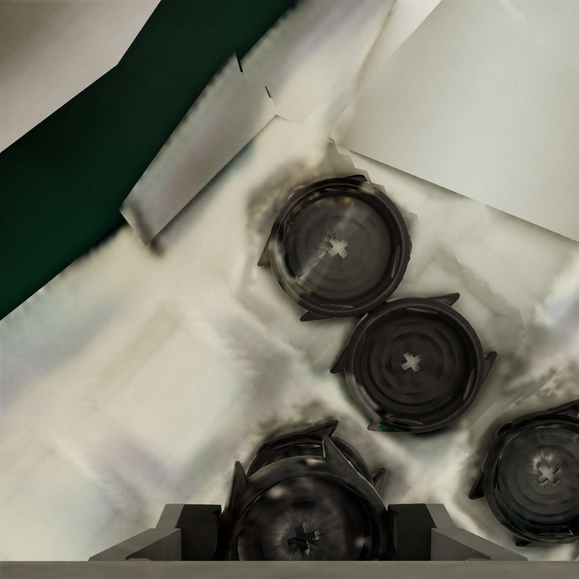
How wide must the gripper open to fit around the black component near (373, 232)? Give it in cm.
4.6 centimeters or so.

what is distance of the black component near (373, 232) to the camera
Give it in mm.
228 millimeters from the camera.

